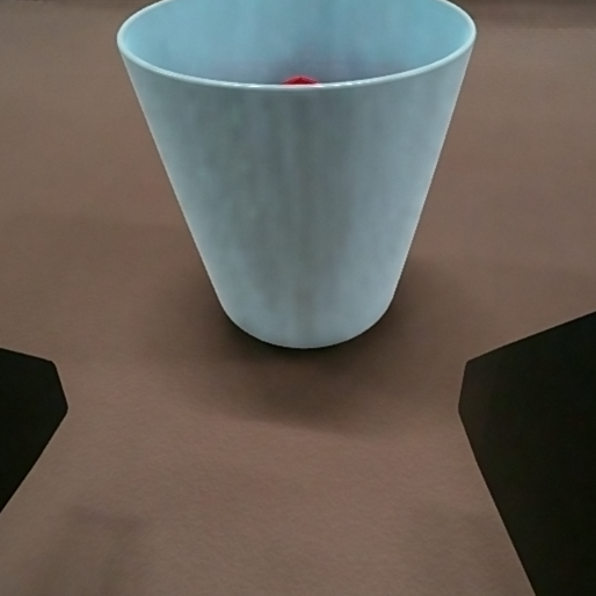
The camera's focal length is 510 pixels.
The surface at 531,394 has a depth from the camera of 6.5 cm.
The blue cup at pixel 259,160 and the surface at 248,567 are 8.4 cm apart.
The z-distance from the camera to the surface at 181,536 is 11.3 cm.
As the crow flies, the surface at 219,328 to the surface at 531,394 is 10.9 cm.
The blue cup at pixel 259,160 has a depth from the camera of 9.8 cm.
